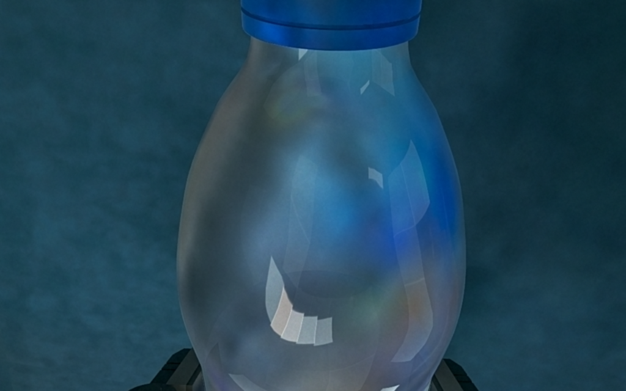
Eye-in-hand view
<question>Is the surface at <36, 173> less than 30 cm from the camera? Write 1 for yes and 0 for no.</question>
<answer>1</answer>
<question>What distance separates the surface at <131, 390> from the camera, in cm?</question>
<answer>Estimated at 10.5 cm.</answer>
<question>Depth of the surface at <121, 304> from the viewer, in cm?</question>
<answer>Close to 17.1 cm.</answer>
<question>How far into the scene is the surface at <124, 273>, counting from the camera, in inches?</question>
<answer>Somewhere near 6.4 in.</answer>
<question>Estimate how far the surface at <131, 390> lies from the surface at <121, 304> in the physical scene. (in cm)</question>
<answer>7.3 cm</answer>
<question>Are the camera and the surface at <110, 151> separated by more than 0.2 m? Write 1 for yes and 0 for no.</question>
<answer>0</answer>
